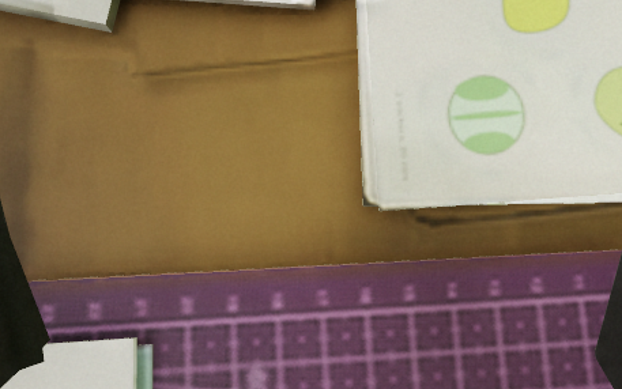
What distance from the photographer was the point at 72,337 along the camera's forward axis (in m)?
0.13

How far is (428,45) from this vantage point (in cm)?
13.8

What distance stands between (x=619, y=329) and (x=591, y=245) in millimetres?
73

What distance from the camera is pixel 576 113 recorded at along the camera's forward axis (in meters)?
0.13

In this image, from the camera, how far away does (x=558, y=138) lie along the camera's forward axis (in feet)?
0.43

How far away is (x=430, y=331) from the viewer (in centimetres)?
12.4

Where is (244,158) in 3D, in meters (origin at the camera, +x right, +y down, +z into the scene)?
(-0.016, -0.009, 0.136)

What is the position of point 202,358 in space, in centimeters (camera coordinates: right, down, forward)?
(-2.4, 3.6, 12.4)

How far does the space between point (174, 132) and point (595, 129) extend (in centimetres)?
10.4

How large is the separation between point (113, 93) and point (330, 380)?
3.39 inches

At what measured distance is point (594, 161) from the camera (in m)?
0.13

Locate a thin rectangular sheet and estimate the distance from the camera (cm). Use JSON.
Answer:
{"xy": [142, 366], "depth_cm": 12.4}

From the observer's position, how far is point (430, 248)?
0.13 metres

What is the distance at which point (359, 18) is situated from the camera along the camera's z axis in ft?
0.46

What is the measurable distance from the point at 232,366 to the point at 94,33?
3.48 inches
